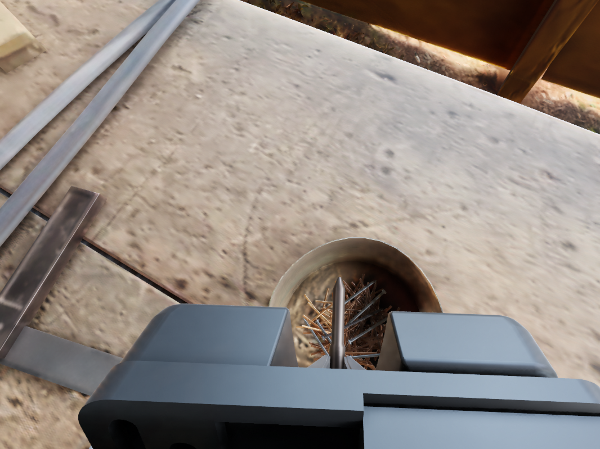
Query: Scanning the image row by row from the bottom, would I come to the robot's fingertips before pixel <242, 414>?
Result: no
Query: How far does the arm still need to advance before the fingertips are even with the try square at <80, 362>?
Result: about 5.4 centimetres
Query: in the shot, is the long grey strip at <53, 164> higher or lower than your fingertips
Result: higher
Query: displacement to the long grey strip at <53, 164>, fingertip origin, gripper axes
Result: left 25.8 centimetres, up 3.9 centimetres, forward 17.3 centimetres
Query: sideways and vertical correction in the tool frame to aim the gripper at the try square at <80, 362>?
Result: left 18.7 centimetres, down 7.2 centimetres
